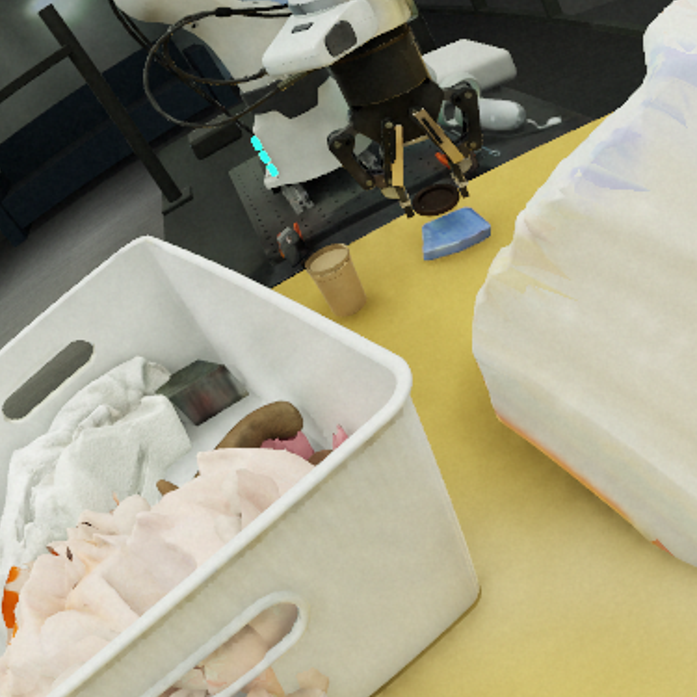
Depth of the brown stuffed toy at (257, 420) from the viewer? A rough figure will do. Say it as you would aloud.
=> forty-three centimetres
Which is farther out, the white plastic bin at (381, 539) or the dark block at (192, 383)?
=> the dark block
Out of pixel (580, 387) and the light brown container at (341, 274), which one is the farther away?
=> the light brown container at (341, 274)
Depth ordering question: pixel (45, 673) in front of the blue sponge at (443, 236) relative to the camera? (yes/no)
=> yes
